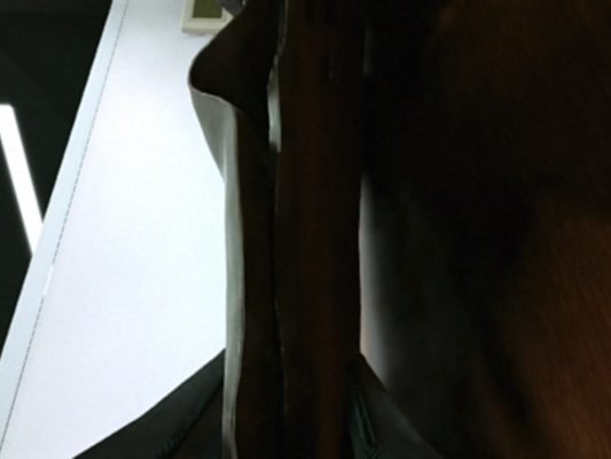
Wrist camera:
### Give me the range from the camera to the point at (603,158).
7.4 cm

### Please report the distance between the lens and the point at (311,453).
8.0 cm

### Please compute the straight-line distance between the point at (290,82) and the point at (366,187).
22.9 cm

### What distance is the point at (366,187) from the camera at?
31.2 cm

